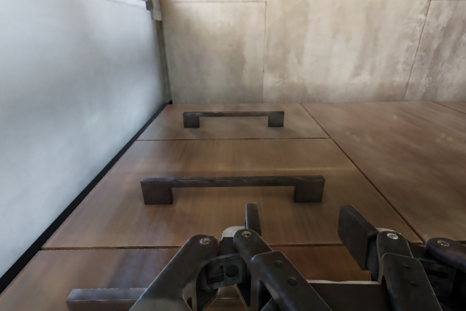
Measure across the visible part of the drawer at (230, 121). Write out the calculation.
True size ~ 38.5 cm
Edges: (151, 122), (314, 120)
Apparent size = sqrt((314 - 151)**2 + (122 - 120)**2) = 163 px
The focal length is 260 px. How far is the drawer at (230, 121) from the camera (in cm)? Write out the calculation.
Distance = focal length * true size / apparent size = 260 * 38.5 / 163 = 61.4 cm
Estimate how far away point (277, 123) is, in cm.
58.3
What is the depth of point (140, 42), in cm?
59.6
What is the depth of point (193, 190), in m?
0.357
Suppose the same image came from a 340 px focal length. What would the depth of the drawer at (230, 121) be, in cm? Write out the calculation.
Distance = focal length * true size / apparent size = 340 * 38.5 / 163 = 80.3 cm
